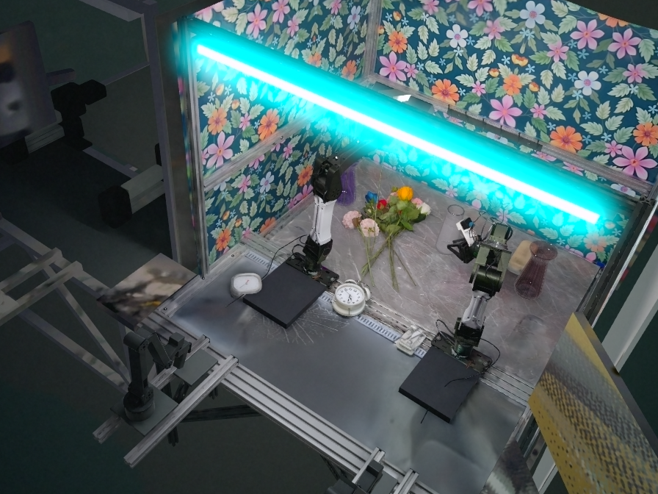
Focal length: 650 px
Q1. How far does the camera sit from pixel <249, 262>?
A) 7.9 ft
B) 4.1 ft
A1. A

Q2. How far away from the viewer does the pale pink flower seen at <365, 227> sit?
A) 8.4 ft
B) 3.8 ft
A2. A

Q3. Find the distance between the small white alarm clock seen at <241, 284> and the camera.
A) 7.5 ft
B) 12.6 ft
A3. A

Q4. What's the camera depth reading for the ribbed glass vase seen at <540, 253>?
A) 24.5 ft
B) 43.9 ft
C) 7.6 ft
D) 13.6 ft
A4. C

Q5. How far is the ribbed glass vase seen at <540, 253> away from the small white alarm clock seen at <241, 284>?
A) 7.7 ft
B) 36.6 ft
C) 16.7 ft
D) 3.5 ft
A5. D

